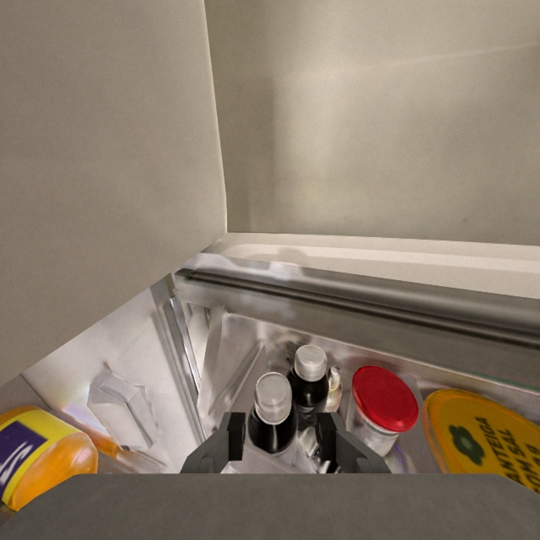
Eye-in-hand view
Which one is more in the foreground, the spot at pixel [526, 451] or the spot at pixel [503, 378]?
Going with the spot at pixel [503, 378].
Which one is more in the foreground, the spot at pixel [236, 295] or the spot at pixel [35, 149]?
Going with the spot at pixel [35, 149].
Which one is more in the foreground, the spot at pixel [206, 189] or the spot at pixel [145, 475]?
Going with the spot at pixel [145, 475].
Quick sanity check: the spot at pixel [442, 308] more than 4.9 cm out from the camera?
Yes
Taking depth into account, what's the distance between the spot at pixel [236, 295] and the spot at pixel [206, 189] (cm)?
Straight line: 8 cm.
